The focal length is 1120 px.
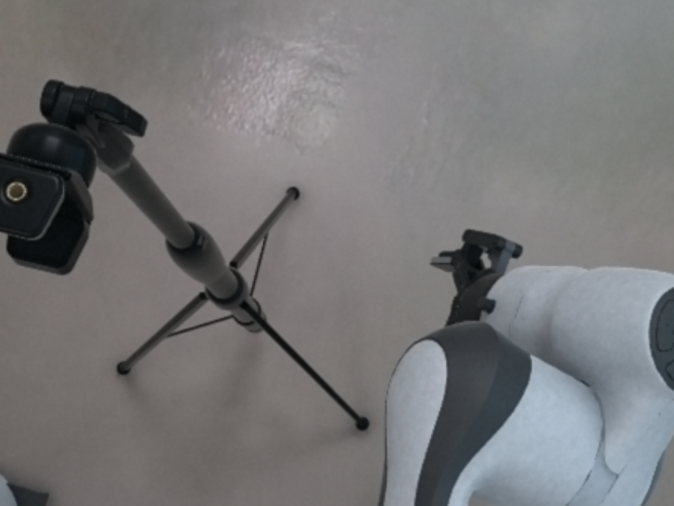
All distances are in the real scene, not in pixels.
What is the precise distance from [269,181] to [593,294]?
77.0 centimetres

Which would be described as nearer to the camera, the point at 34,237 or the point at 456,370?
the point at 34,237

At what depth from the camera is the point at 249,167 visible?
4.678 feet

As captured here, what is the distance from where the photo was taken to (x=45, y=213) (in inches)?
18.27

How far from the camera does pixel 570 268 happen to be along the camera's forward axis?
2.540 feet

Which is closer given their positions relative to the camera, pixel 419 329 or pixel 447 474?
pixel 447 474

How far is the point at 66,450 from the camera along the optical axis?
136.9 centimetres

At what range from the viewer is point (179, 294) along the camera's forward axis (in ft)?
4.590

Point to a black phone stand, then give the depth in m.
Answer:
[49, 181], 0.467 m

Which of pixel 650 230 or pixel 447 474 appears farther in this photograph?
pixel 650 230

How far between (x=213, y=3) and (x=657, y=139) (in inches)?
23.66

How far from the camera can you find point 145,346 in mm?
1254

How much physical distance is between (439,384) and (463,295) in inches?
8.28

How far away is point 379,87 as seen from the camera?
1440 mm

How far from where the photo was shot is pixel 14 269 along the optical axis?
1411mm

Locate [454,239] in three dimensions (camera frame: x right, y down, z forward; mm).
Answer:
(147, -17, 1401)

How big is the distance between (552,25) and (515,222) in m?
0.268

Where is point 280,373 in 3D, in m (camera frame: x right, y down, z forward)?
(-0.069, 0.148, 1.378)
